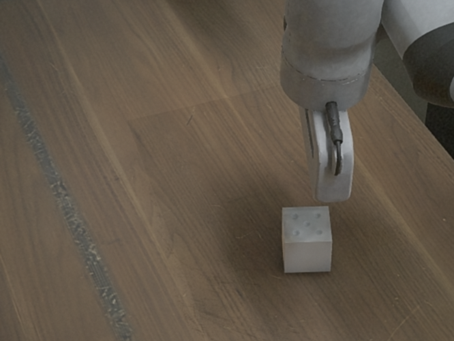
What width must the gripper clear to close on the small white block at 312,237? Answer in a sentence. Side to side, the width of the small white block at 312,237 is about 5.5 cm.
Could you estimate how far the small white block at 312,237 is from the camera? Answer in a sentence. Relative to the camera, the small white block at 312,237 sits at a depth of 113.3 cm.
